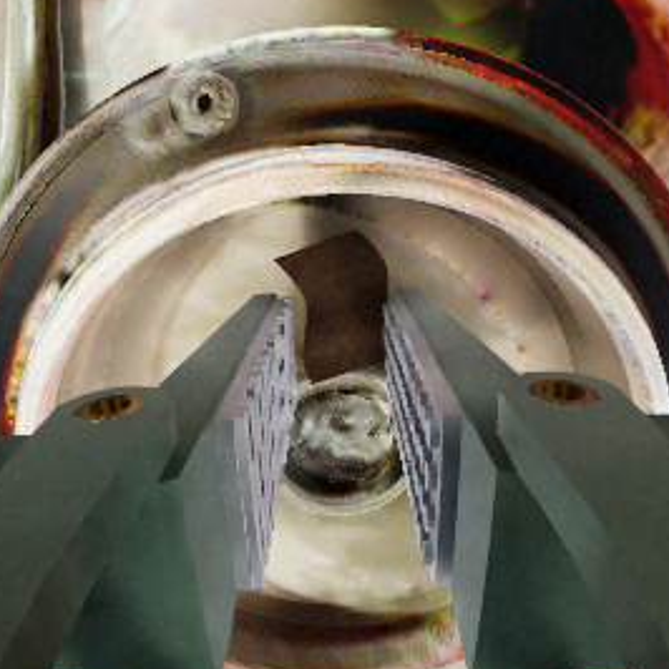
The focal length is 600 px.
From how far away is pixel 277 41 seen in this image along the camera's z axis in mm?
97

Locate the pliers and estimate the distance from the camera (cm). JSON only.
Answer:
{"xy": [36, 86], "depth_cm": 11.3}

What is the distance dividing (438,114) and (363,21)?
0.04 m

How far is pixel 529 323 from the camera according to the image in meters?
0.14

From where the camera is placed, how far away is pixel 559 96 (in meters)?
0.10

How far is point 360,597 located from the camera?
7.03 inches

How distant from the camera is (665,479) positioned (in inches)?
1.24

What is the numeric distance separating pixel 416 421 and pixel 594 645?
0.04 metres

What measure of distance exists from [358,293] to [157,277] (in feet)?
0.17

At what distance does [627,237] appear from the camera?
0.377ft

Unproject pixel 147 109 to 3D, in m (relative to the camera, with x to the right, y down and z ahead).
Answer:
(-0.035, -0.044, 0.106)

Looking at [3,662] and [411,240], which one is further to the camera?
[411,240]

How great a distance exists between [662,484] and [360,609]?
16.8 centimetres

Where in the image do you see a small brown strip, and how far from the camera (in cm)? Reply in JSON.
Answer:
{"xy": [333, 285], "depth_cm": 12.0}

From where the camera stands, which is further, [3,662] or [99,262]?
[99,262]

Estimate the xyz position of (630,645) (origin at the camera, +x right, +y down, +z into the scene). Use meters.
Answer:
(0.014, 0.014, 0.022)

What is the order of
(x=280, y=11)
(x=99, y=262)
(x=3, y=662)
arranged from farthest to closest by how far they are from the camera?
(x=280, y=11), (x=99, y=262), (x=3, y=662)

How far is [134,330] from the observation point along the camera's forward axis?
144 mm

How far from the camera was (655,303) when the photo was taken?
4.73 inches
